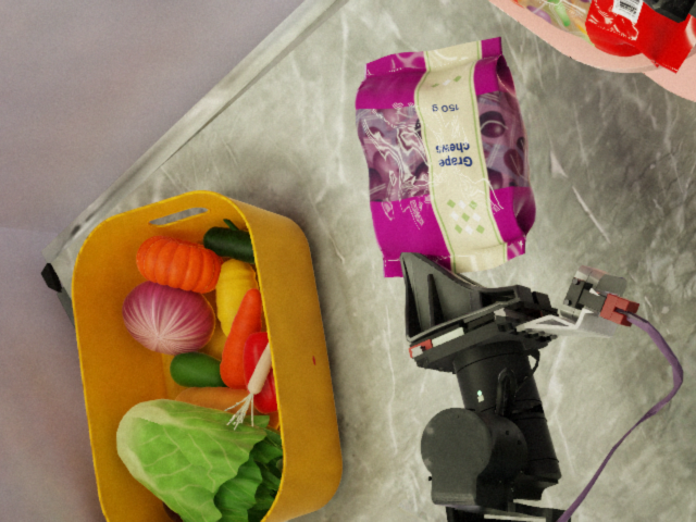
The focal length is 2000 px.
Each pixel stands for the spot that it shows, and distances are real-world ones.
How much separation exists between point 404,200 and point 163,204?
377mm

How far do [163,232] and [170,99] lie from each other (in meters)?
0.151

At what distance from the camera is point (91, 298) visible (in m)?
1.893

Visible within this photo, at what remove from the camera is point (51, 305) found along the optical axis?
6.642 ft

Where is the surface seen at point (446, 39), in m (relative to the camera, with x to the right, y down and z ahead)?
(0.089, -0.200, 1.807)

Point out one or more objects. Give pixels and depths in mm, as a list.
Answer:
- green vegetable toy [202, 371]: 1889 mm
- purple grape candy bag [469, 190]: 1491 mm
- orange pumpkin toy [185, 262]: 1861 mm
- white vegetable toy [259, 372]: 1797 mm
- purple onion toy [170, 325]: 1873 mm

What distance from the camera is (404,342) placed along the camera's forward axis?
5.944ft

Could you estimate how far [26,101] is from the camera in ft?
6.082

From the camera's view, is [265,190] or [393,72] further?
[265,190]

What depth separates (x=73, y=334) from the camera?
6.626ft

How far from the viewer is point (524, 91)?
1760 millimetres

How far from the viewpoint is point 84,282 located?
1.887 m

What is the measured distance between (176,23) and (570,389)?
50.2 cm

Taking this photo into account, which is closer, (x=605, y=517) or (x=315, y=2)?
(x=605, y=517)

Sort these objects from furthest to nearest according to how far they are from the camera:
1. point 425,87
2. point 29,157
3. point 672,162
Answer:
point 29,157
point 672,162
point 425,87

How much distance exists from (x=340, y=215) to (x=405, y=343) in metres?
0.138

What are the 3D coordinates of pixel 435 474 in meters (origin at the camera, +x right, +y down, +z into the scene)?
(0.062, 0.150, 1.403)

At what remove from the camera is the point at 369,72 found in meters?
1.574
